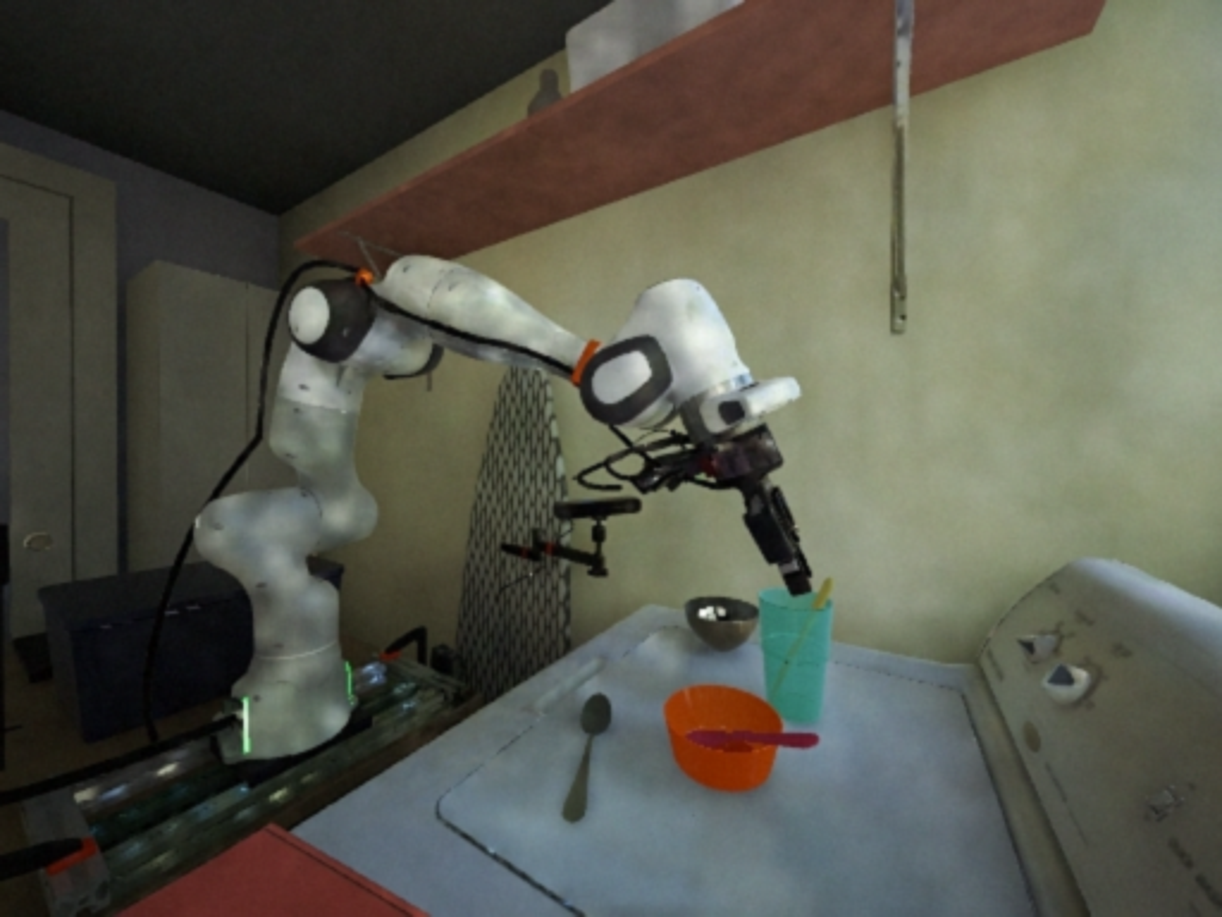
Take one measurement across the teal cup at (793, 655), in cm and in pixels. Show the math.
Physical size ≈ 7.4 cm
Edges: (763, 655), (829, 655)
Size in pixels = 829 - 763 = 66 px
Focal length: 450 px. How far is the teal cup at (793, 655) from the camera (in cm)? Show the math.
Distance from the camera = focal length × physical size / size in pixels = 450 × 7.4 / 66 = 50.5 cm
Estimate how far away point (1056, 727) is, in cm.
41.2
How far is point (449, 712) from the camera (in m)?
0.863
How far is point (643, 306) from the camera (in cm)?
48.3
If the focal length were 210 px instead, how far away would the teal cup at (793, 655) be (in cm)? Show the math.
Distance from the camera = focal length × physical size / size in pixels = 210 × 7.4 / 66 = 23.5 cm
